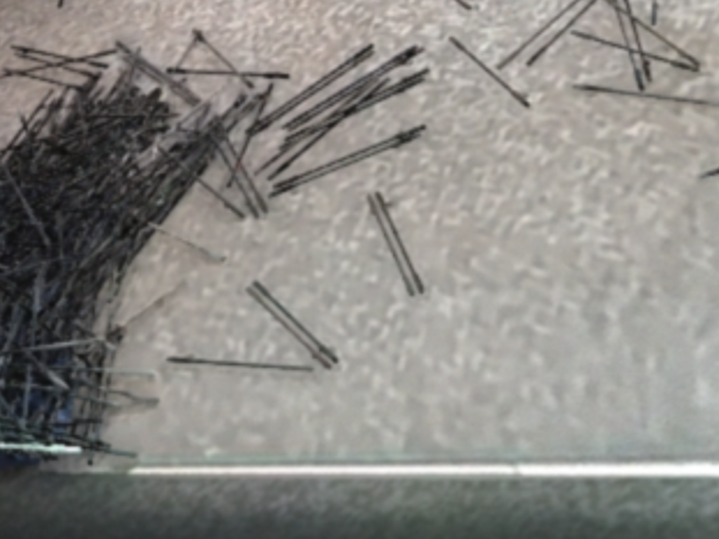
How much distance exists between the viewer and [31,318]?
1735mm

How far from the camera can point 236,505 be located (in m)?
1.57

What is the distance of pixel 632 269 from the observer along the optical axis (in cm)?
159.8

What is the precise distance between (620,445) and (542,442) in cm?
5.1

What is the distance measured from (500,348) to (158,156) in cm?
39.2

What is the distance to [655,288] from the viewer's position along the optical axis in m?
1.58

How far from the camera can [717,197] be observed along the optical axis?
63.64 inches

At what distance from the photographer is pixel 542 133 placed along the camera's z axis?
5.663ft

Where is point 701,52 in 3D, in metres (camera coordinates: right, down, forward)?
(0.235, -0.149, 1.726)

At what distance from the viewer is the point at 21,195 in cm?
181.1

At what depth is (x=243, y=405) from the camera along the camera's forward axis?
5.374 ft

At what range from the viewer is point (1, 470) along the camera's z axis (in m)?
1.68

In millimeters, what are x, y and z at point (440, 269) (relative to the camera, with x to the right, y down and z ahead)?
(54, 0, 1664)

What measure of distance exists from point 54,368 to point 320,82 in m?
0.32

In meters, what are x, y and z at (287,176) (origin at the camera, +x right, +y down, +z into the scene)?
(-0.052, -0.067, 1.794)
